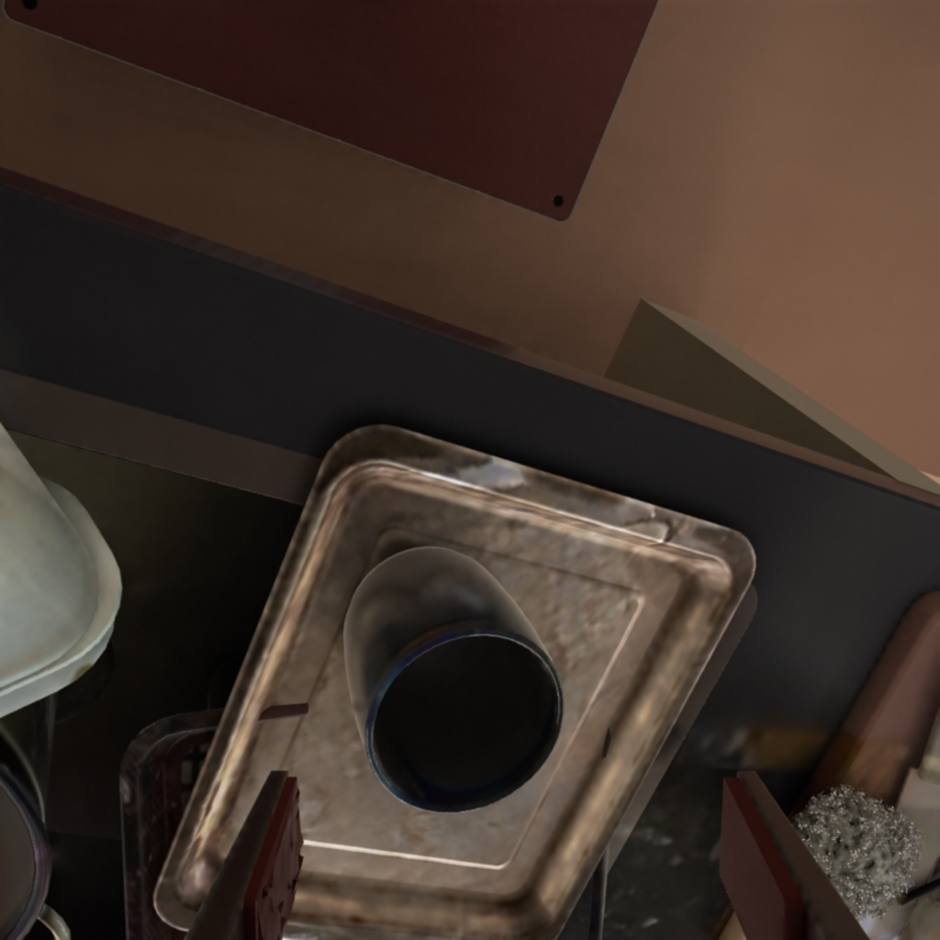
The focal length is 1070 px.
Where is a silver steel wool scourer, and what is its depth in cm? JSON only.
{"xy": [882, 863], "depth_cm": 54.2}
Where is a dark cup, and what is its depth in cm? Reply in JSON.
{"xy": [424, 622], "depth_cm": 38.3}
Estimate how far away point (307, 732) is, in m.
0.479
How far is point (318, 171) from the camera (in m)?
1.366
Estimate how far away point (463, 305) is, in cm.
149.4
